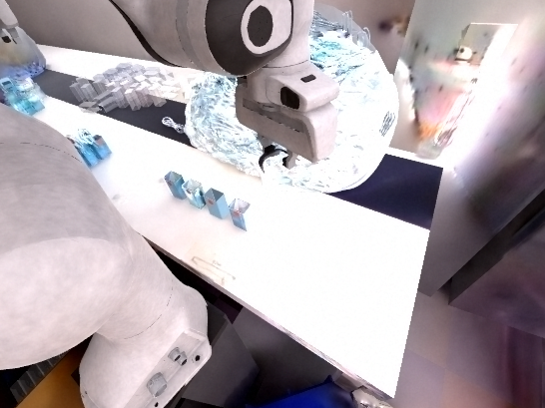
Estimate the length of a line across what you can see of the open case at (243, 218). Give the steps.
Real size ≈ 7.8 cm
Endpoints: (237, 198), (247, 231)
Size in pixels = √((247 - 237)² + (231 - 198)²) = 34 px
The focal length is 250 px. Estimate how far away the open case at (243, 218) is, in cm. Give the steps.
Distance from the camera = focal length × real size / size in pixels = 250 × 7.8 / 34 = 57.4 cm
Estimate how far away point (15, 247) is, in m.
0.119
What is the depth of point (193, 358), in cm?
40.3
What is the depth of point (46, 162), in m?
0.174
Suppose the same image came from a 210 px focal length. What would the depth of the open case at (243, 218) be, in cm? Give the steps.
Distance from the camera = focal length × real size / size in pixels = 210 × 7.8 / 34 = 48.2 cm
